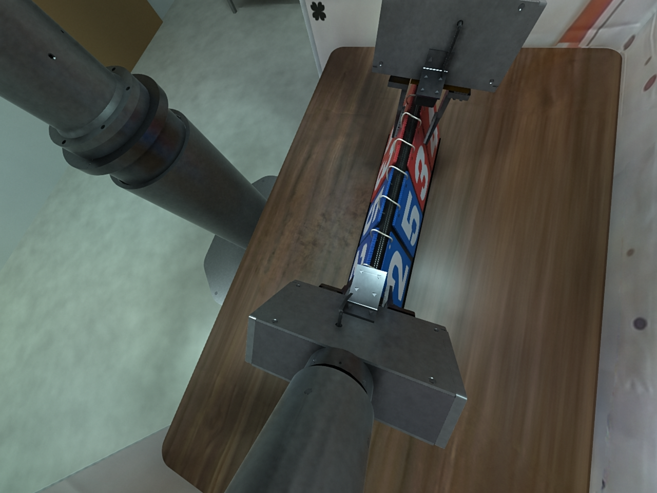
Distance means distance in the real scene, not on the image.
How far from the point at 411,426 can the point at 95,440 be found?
1.900 metres

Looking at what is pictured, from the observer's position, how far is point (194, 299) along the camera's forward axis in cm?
133.5

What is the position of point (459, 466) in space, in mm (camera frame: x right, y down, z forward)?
(182, 305, 321)

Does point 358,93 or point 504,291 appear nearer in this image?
point 504,291

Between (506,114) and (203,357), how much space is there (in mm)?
761

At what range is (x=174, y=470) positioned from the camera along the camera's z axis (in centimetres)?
40.0

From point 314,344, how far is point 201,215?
41.2 cm

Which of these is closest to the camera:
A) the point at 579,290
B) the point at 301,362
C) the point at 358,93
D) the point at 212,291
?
the point at 301,362

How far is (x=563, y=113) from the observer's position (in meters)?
0.432

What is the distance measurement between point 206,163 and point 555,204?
1.973 ft

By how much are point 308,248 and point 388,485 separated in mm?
384

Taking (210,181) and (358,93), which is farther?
(358,93)

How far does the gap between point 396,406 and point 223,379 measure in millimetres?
394

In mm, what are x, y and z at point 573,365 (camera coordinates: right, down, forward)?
(345, 168, 326)

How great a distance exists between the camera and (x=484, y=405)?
334 millimetres

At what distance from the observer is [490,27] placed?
226 mm

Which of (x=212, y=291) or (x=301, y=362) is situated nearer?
(x=301, y=362)

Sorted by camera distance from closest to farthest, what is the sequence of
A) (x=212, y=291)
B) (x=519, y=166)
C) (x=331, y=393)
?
(x=331, y=393), (x=519, y=166), (x=212, y=291)

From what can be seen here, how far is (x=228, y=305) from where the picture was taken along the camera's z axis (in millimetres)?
467

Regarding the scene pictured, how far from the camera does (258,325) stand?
166 millimetres

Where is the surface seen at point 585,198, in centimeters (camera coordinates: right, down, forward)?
(42.6, -7.9, 38.3)

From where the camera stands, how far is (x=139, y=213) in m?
1.630

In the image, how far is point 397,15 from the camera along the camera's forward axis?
23.9 centimetres
